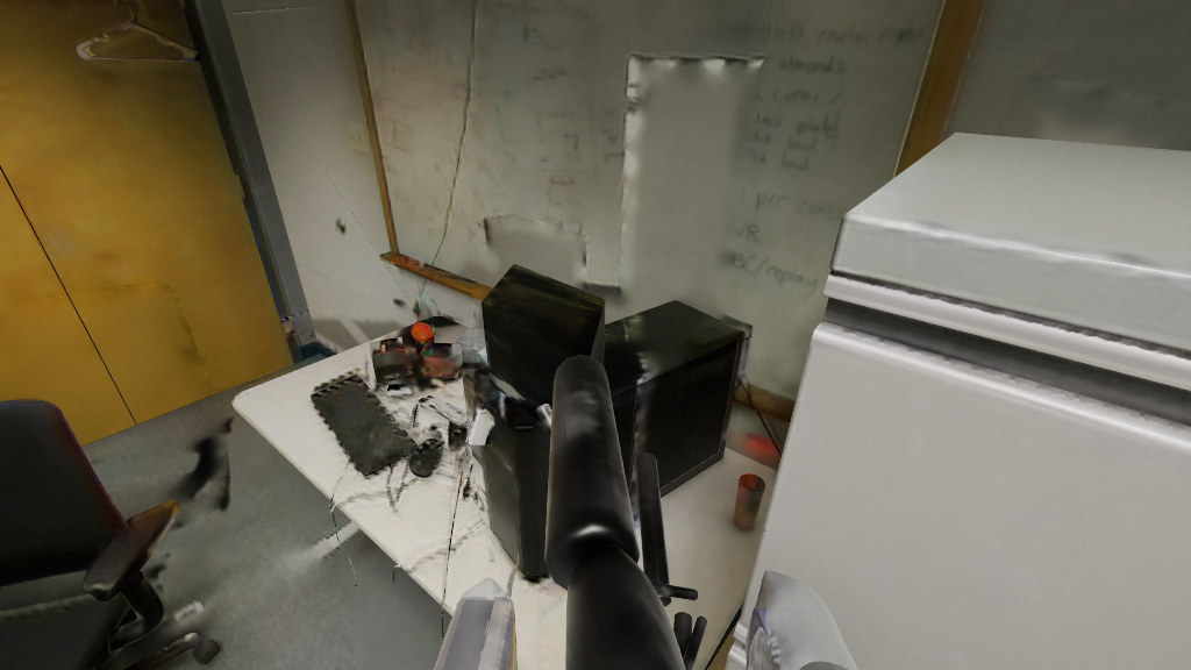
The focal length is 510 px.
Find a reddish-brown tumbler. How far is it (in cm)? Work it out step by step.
Position in the image: (746, 518)
Edges: (744, 529), (753, 474)
Size in pixels = √((753 - 744)² + (529 - 474)²) = 56 px
Real size ≈ 12.6 cm
Distance = focal length × real size / size in pixels = 510 × 12.6 / 56 = 114.8 cm
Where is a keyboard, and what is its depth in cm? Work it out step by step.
Position in the image: (356, 406)
Edges: (339, 439), (386, 407)
Size in pixels = √((386 - 339)² + (439 - 407)²) = 57 px
Real size ≈ 15.6 cm
Distance = focal length × real size / size in pixels = 510 × 15.6 / 57 = 139.6 cm
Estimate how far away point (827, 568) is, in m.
0.33
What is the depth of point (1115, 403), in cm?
22.5
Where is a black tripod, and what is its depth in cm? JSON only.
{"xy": [603, 569], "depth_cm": 8.0}
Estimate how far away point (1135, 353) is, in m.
0.20
